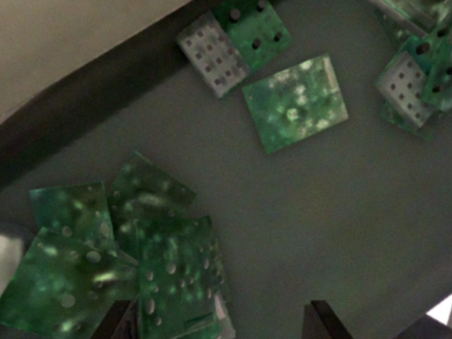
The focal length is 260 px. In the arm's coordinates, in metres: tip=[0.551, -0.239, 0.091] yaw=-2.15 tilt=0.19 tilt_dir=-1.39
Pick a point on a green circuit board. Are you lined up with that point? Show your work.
Green circuit board: pixel (160, 259)
Going straight down, the gripper lands at: (203, 265)
Gap right in the picture ≈ -0.030 m
Gap up in the picture ≈ 0.011 m
Picture right, in the arm's axes = (cos(yaw), sin(yaw)) = (cos(-2.15), sin(-2.15)) = (-0.547, -0.837)
Picture up, in the arm's axes = (-sin(yaw), cos(yaw)) = (0.837, -0.547)
Move = gap right × picture right + gap up × picture up = -0.030 × (-0.547, -0.837) + 0.011 × (0.837, -0.547) = (0.026, 0.019) m
New position = tip + move = (0.551, -0.239) + (0.026, 0.019) = (0.577, -0.220) m
Length of the move = √(0.026² + 0.019²) = 0.032 m
Lined up (within 0.02 m)? 0.032 ≥ 0.02, so no
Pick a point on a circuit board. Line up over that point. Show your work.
Circuit board: pixel (291, 106)
Going straight down, the gripper lands at: (203, 265)
Gap right in the picture ≈ 0.074 m
Gap up in the picture ≈ 0.122 m
Picture right, in the arm's axes = (cos(yaw), sin(yaw)) = (cos(-2.15), sin(-2.15)) = (-0.547, -0.837)
Picture up, in the arm's axes = (-sin(yaw), cos(yaw)) = (0.837, -0.547)
Move = gap right × picture right + gap up × picture up = 0.074 × (-0.547, -0.837) + 0.122 × (0.837, -0.547) = (0.062, -0.129) m
New position = tip + move = (0.551, -0.239) + (0.062, -0.129) = (0.613, -0.368) m
Length of the move = √(0.062² + (-0.129)²) = 0.143 m
Lined up to begin with (within 0.02 m)? 0.143 ≥ 0.02, so no
